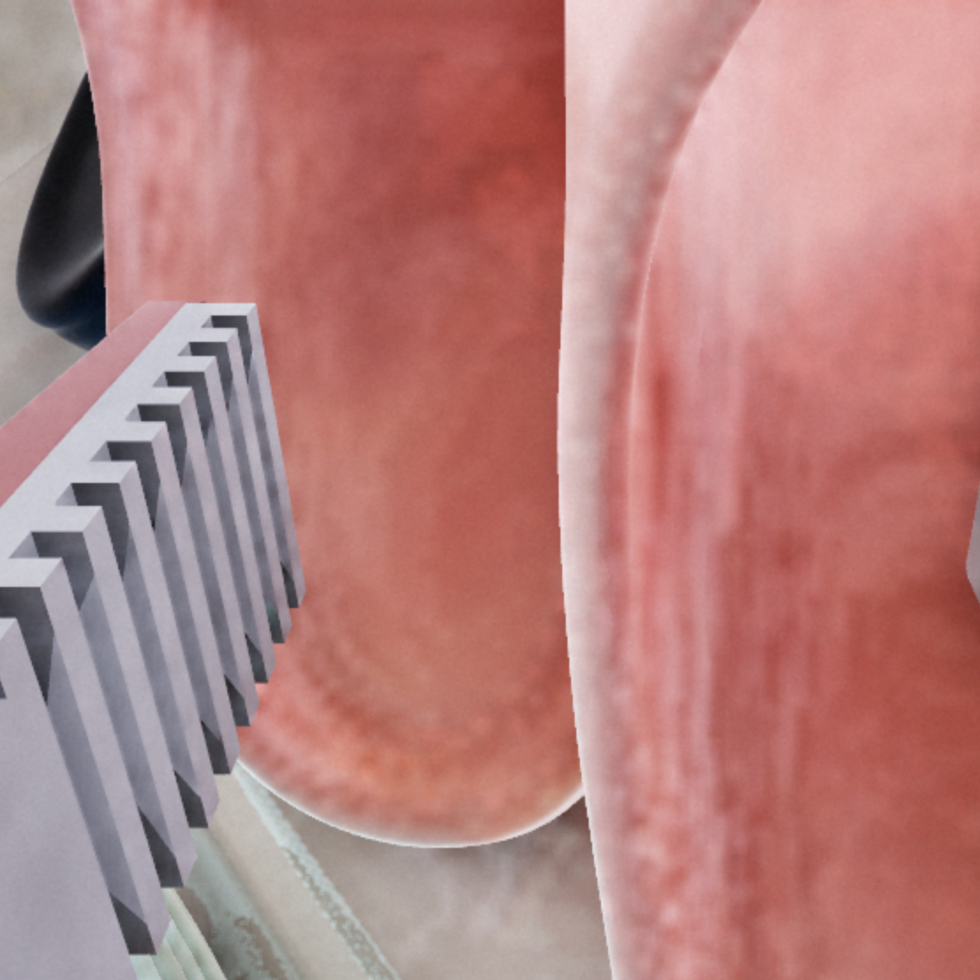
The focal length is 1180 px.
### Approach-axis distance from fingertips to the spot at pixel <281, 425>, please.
roughly 81 millimeters

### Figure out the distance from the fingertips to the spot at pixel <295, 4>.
roughly 134 millimeters

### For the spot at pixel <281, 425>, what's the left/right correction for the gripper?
left by 48 millimeters

